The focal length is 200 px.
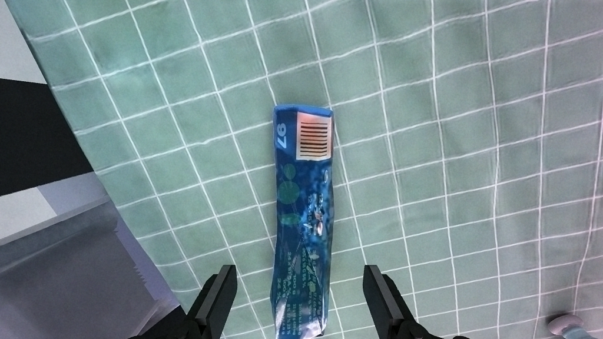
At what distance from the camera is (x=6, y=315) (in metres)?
0.226

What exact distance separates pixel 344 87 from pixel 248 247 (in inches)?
7.51

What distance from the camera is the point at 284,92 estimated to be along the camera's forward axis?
0.179m

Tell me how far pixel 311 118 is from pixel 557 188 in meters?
0.261

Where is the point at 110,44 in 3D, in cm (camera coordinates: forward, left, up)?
(16.9, 16.2, 10.6)

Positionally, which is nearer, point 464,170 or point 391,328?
point 391,328

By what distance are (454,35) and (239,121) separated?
0.197 metres

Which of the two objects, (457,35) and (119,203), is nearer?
(457,35)

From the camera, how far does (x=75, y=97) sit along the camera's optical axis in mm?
177

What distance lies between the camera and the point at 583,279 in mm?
230

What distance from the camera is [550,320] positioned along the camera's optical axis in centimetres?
24.7

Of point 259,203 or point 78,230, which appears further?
point 78,230

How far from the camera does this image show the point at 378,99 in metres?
0.180

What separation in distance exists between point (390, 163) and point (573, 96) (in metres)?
0.166

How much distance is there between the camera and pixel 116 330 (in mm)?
314

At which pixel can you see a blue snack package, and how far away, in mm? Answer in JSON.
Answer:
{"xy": [300, 196], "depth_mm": 164}

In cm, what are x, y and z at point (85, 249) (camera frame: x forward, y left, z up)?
(31.0, 33.6, -12.4)

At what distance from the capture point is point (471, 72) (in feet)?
0.567
